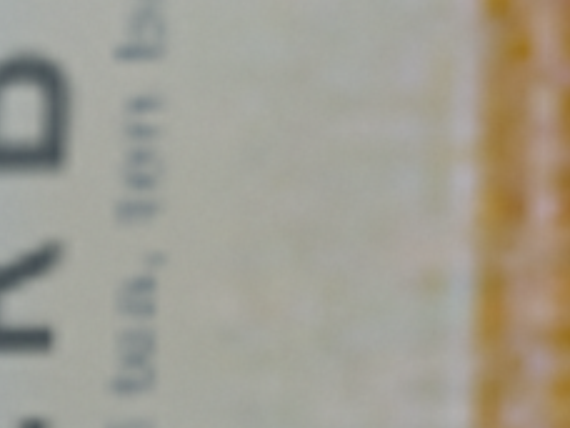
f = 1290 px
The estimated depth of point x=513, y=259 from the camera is 0.114 m.
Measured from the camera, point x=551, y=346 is 0.114 m away.
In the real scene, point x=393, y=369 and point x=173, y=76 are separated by 0.032 m, point to point.
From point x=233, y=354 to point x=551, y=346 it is 0.028 m.
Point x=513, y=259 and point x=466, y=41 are 0.019 m apart.
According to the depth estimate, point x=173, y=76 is 0.112 m from the camera.
